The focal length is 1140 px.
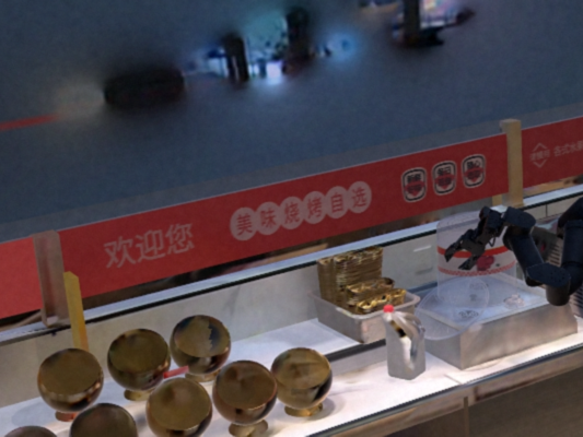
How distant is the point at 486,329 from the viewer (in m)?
4.000

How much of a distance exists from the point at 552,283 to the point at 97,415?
1.474m

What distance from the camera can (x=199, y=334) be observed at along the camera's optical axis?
3955 mm

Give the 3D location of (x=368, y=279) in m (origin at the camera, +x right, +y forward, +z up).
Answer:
(0.280, 4.153, -0.222)

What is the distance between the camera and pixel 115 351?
12.479 feet

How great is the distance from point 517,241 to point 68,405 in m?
1.533

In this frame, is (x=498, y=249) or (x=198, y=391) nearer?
(x=198, y=391)

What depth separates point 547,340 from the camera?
4.154 m

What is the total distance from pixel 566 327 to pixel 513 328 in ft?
0.823

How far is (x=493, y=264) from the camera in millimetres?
4141

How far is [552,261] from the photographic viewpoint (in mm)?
4450

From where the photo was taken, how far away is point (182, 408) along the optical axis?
144.34 inches

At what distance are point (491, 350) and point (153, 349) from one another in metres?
1.193

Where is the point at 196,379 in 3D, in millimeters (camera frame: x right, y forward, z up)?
(-320, 3826, -543)

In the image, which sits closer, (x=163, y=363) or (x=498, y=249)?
(x=163, y=363)

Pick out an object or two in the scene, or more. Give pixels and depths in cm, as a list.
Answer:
- jug (410,341): 391.2 cm

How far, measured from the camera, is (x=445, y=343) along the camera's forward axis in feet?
13.251
